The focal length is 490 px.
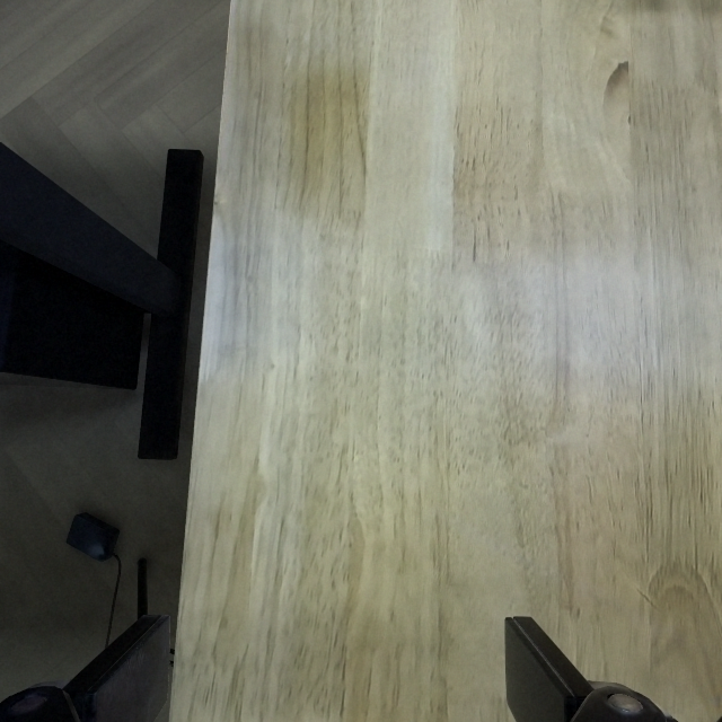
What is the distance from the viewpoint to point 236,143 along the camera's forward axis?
0.931ft

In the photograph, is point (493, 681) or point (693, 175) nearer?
point (493, 681)

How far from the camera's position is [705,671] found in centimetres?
24.1

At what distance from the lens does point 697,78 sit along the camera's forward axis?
0.935 ft

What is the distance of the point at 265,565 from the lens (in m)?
0.25

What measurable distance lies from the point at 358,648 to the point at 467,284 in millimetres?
199

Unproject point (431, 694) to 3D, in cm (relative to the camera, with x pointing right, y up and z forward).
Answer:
(3.5, -16.6, 24.2)

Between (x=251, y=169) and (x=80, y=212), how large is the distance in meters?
0.41

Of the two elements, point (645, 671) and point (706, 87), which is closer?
point (645, 671)

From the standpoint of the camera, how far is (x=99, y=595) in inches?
35.19

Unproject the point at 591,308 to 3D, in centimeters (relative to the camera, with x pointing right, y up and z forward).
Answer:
(12.7, 2.9, 26.7)

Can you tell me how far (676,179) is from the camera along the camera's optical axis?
27.7 cm

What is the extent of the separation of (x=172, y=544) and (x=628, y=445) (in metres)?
0.87

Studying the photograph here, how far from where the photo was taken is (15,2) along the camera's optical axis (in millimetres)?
1066

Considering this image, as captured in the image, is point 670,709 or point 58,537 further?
point 58,537

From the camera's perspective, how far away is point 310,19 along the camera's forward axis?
294 mm

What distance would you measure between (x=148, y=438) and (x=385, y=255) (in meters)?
0.74
